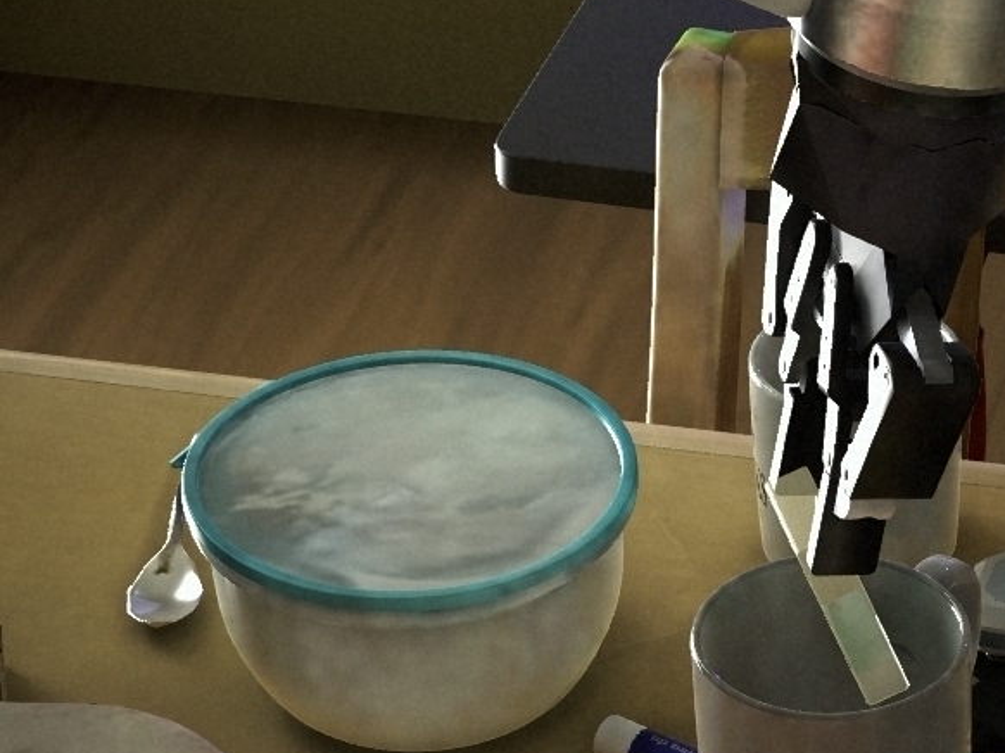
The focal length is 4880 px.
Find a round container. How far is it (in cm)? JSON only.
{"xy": [532, 645], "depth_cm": 166.9}
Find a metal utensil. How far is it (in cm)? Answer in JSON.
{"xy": [159, 582], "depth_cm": 178.6}
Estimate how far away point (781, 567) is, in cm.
158.2
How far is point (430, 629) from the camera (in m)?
1.649
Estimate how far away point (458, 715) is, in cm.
167.5
